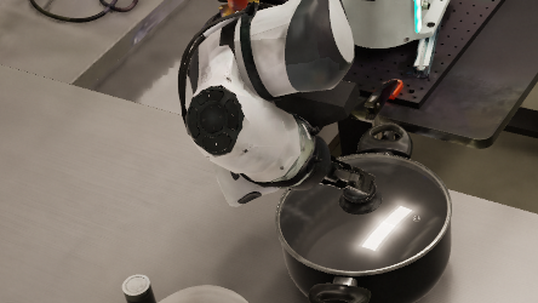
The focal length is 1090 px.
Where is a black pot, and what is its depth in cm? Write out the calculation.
Location: (365, 302)
Opposite edges: (296, 285), (448, 263)
Apparent size = √((448 − 296)² + (285 − 263)²) = 154 px
Real size ≈ 21.2 cm
Depth = focal length × real size ÷ apparent size = 1090 × 21.2 ÷ 154 = 150.1 cm
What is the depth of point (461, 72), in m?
1.82
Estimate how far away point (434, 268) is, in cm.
148.7
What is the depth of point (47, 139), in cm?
195.7
